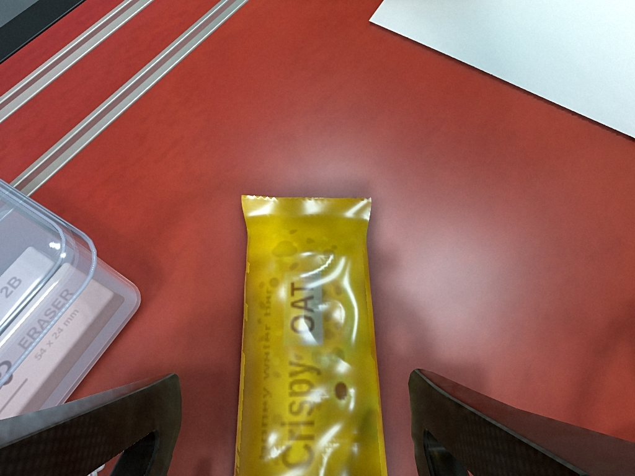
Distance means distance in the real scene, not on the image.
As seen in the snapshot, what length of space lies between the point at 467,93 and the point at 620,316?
111mm

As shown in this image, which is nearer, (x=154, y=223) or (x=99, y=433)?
(x=99, y=433)

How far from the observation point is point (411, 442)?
4.90 inches

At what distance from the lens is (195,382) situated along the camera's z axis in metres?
0.134

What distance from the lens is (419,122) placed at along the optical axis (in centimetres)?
17.4

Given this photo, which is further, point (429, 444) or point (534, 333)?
point (534, 333)

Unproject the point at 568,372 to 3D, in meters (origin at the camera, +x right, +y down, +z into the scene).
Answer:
(0.085, 0.046, 0.131)

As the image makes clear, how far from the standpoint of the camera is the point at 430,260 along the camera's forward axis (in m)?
0.148

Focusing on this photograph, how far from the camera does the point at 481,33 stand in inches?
7.56

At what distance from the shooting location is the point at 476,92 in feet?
0.590

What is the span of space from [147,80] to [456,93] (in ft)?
0.487

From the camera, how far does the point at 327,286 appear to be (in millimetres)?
132

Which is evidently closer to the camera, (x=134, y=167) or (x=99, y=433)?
(x=99, y=433)

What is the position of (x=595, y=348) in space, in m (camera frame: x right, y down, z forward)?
(0.096, 0.038, 0.134)

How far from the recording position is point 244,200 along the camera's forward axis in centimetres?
15.5

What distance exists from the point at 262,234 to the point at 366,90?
0.294ft

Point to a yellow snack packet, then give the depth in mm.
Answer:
(310, 407), 117 mm

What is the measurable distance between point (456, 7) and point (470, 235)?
12.9 cm
